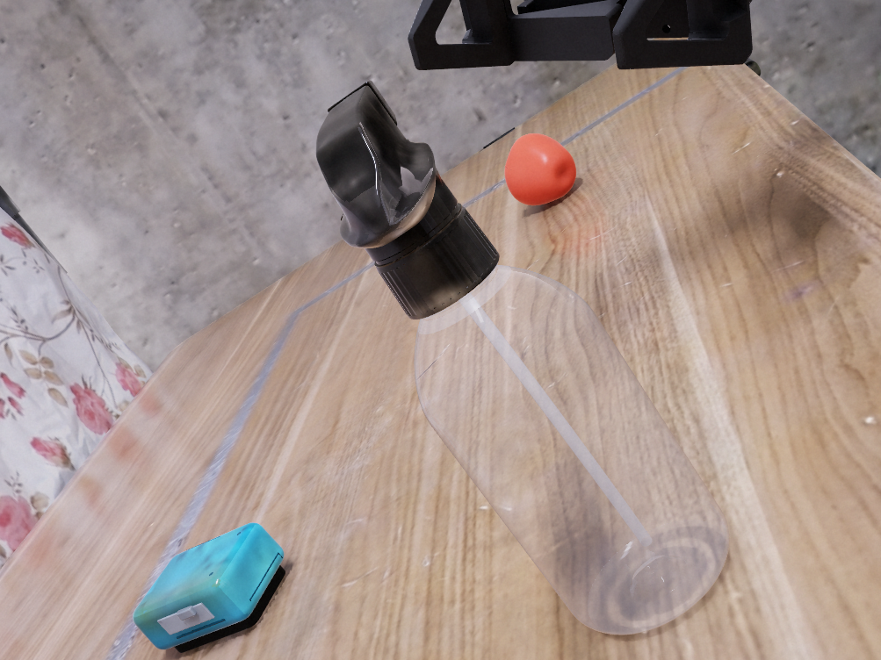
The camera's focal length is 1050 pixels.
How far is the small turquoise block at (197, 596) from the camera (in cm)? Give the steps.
True size ≈ 7.7 cm
Endpoints: (135, 624), (281, 561)
Apparent size = sqrt((281 - 135)^2 + (624 - 561)^2) = 159 px
Depth = focal length * true size / apparent size = 1050 * 7.7 / 159 = 50.8 cm
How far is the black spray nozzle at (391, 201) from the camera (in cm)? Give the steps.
True size ≈ 6.9 cm
Endpoints: (330, 107), (456, 301)
Apparent size = sqrt((456 - 330)^2 + (301 - 107)^2) = 231 px
Depth = focal length * true size / apparent size = 1050 * 6.9 / 231 = 31.4 cm
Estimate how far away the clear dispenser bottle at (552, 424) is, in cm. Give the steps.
True size ≈ 11.8 cm
Endpoints: (461, 298), (687, 610)
Apparent size = sqrt((687 - 461)^2 + (610 - 298)^2) = 385 px
Depth = focal length * true size / apparent size = 1050 * 11.8 / 385 = 32.2 cm
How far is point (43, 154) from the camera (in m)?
1.245
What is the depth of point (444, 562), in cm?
44.9
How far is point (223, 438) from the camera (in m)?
0.828
